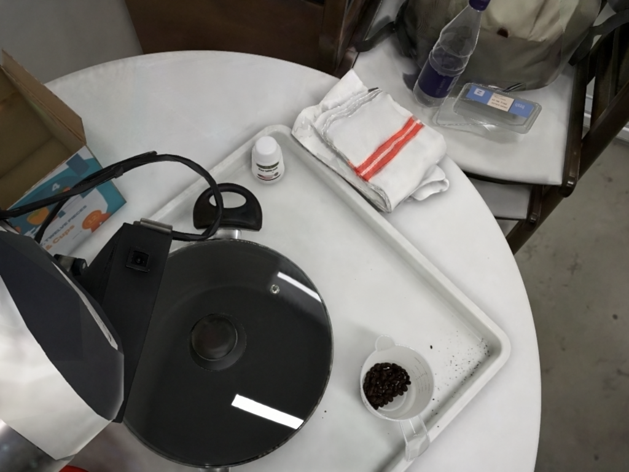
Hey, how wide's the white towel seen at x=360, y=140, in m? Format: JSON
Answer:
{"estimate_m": 0.180}
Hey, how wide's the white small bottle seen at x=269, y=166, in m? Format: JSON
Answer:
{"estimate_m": 0.041}
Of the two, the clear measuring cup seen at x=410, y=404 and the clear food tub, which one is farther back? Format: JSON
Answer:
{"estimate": "clear food tub"}
